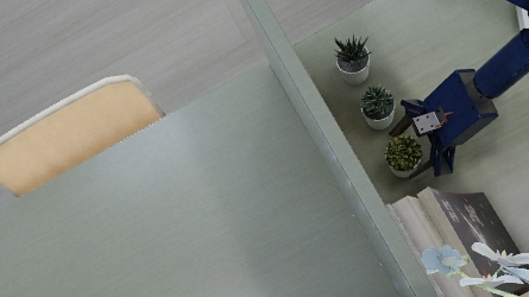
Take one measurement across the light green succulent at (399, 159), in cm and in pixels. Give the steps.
True size: about 6.9 cm
Endpoints: (394, 173), (410, 136)
Size in pixels = sqrt((410 - 394)^2 + (173 - 136)^2) = 40 px
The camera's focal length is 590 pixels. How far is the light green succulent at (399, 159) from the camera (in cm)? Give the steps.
Distance from the camera = focal length * true size / size in pixels = 590 * 6.9 / 40 = 101.8 cm
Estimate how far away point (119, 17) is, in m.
2.111
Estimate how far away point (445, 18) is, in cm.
107.4
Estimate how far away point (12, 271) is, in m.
1.137
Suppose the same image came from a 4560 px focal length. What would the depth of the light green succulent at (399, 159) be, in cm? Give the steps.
Distance from the camera = focal length * true size / size in pixels = 4560 * 6.9 / 40 = 786.6 cm
